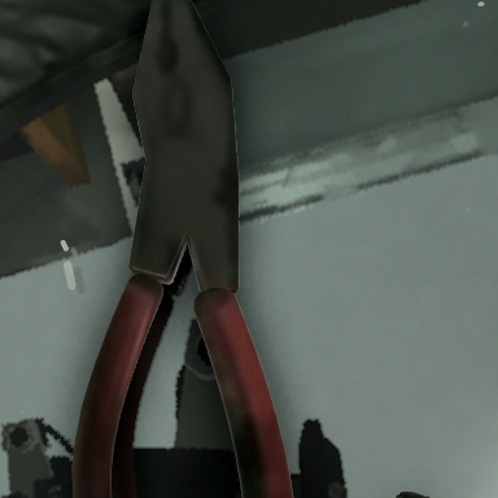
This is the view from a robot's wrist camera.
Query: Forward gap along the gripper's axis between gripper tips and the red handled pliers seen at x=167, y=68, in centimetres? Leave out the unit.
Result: 7.9
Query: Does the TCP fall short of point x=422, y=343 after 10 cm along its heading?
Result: No.
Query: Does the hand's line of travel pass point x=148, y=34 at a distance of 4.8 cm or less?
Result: No.
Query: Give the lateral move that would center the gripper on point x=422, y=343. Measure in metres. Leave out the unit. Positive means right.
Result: 0.064
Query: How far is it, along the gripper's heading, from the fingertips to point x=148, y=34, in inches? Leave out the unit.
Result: 3.3
